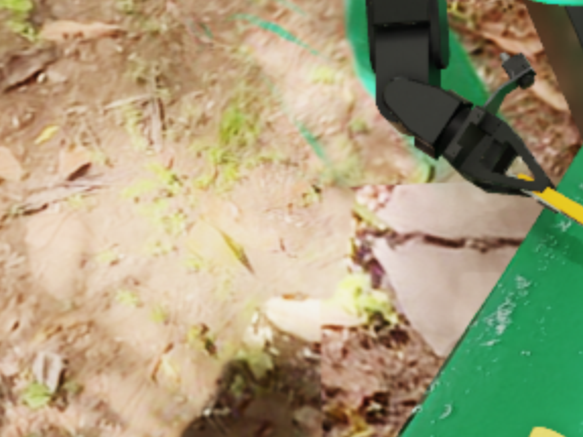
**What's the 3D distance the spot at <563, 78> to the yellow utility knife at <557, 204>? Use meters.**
1.0m.

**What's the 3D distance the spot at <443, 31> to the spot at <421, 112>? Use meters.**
0.1m.

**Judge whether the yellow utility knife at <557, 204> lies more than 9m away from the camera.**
No.

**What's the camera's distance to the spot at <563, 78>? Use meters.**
5.5m.

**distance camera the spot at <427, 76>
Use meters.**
4.6m.

